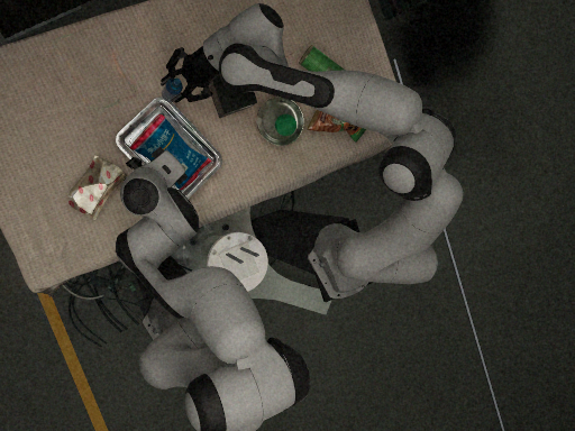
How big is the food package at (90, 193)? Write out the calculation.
Real size ≈ 15.0 cm
Opposite edges: (78, 210), (112, 164)
Size in pixels = √((112 − 78)² + (210 − 164)²) = 57 px
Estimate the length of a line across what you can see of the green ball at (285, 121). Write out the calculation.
Real size ≈ 5.9 cm
Opposite edges: (285, 114), (285, 135)
Size in pixels = 135 − 114 = 21 px
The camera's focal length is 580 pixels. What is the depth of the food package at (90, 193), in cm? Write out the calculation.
Distance from the camera = focal length × real size ÷ size in pixels = 580 × 15.0 ÷ 57 = 152.6 cm
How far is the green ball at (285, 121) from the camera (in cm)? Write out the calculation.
Distance from the camera = focal length × real size ÷ size in pixels = 580 × 5.9 ÷ 21 = 163.0 cm
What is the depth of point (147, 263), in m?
1.143
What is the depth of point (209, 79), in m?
1.365
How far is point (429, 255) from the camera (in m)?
1.403
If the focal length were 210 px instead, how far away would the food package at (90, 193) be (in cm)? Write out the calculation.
Distance from the camera = focal length × real size ÷ size in pixels = 210 × 15.0 ÷ 57 = 55.3 cm
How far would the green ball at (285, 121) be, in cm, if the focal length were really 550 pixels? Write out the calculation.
Distance from the camera = focal length × real size ÷ size in pixels = 550 × 5.9 ÷ 21 = 154.5 cm
